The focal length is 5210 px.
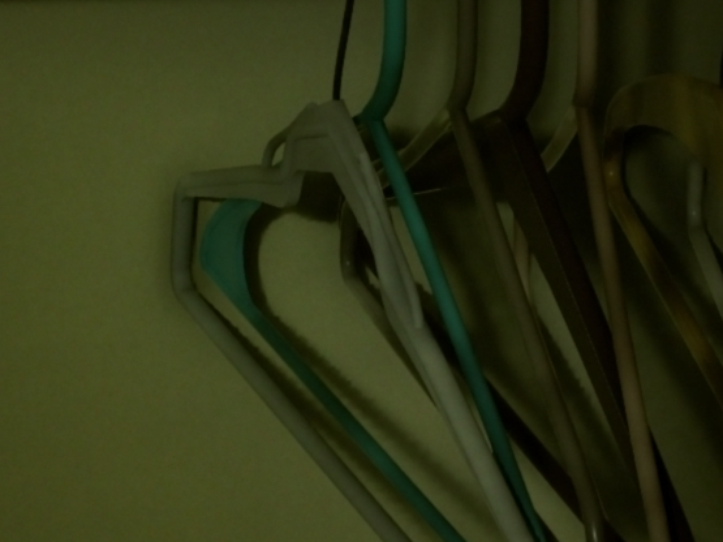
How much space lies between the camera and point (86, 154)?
213.0 centimetres

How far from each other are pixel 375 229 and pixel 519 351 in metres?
0.316

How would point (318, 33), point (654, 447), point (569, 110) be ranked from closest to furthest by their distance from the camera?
point (654, 447), point (569, 110), point (318, 33)

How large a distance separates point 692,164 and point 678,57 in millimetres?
44

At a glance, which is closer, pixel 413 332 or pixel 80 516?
pixel 413 332

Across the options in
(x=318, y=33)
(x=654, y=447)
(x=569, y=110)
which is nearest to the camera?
(x=654, y=447)

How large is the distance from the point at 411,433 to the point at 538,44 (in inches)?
13.53

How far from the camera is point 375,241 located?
1863mm

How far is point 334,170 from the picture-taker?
75.04 inches

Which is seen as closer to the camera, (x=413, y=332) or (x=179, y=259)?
(x=413, y=332)

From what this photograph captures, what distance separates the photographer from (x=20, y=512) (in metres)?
2.174

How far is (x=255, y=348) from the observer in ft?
7.087

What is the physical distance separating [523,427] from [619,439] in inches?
4.77

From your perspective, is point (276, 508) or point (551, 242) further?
point (276, 508)

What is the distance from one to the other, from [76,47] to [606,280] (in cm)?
35.4

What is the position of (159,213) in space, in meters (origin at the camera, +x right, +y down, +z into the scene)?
(-0.083, -0.024, 2.139)

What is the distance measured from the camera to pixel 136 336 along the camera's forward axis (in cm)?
215.5

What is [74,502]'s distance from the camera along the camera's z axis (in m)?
2.174

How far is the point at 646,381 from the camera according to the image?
7.144ft

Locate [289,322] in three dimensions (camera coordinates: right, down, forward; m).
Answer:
(-0.030, 0.021, 2.158)

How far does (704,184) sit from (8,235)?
0.288 m

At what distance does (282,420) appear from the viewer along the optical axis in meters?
2.007

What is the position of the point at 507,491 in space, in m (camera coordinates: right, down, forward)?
(0.050, 0.075, 1.771)
